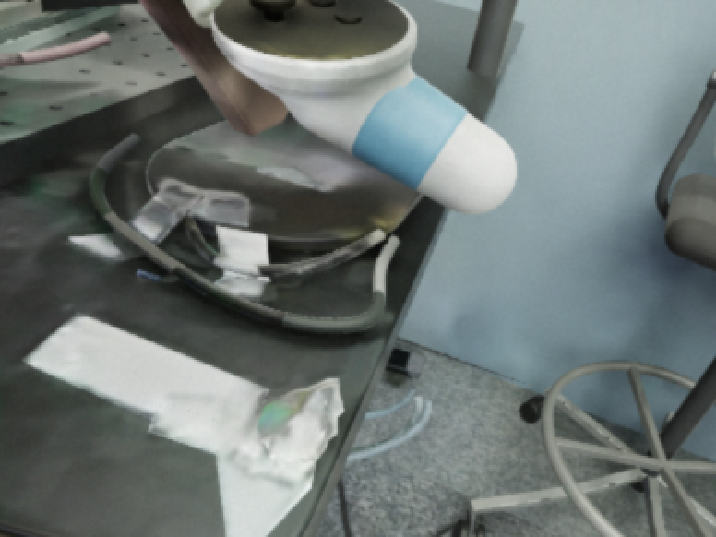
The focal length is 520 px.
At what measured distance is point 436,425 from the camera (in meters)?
1.225

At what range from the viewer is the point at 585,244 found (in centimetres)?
110.4

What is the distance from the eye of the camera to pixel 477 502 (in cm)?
95.6

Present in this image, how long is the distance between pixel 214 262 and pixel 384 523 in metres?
0.964

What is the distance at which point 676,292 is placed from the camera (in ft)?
3.496

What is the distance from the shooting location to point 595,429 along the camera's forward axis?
1.125 metres

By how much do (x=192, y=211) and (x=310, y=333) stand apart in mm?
74

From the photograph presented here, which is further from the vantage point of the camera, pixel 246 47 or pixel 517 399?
pixel 517 399

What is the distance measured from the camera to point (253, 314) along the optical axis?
16.4cm

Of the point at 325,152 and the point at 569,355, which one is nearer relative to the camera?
the point at 325,152

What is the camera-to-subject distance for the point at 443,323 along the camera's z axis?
54.06 inches

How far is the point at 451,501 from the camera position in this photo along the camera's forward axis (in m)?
1.055

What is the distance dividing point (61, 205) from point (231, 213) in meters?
0.060

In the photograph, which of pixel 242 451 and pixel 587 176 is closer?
pixel 242 451

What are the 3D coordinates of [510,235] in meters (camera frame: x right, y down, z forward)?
(0.359, -0.078, 1.172)

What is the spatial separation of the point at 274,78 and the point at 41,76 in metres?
0.174

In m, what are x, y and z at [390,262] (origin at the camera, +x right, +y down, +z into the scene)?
(0.014, -0.002, 0.204)
